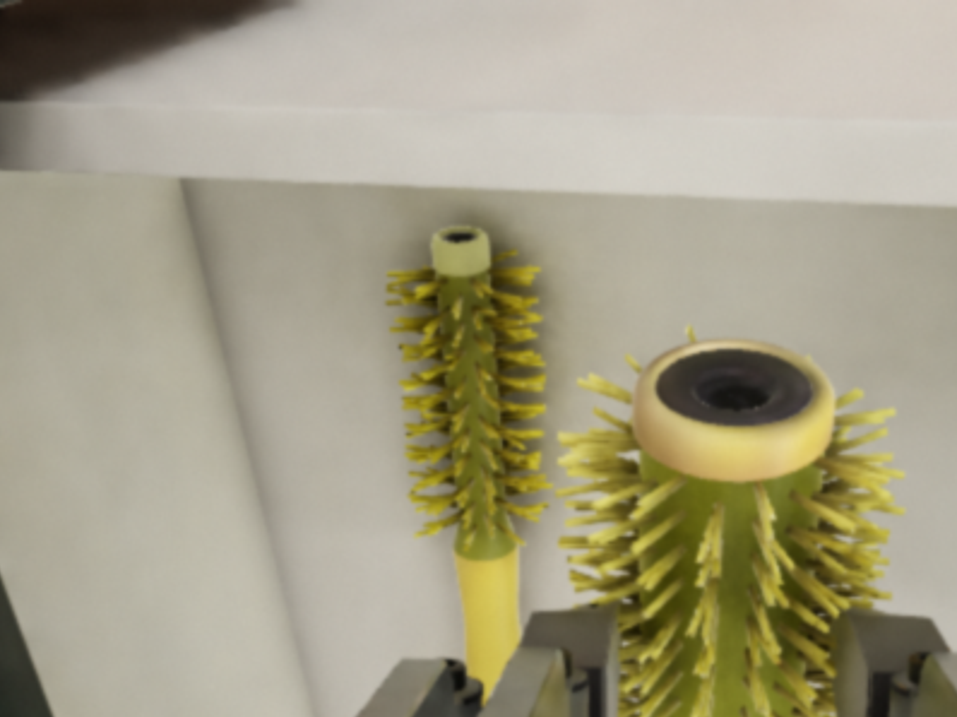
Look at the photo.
Query: Does the ray from the fingers go within 1 inch of the small green round brush at (458, 277)? (Y/N)
Result: N
Query: How much approach distance remains between the fingertips and the small green round brush at (458, 277)?
Result: About 4.0 inches
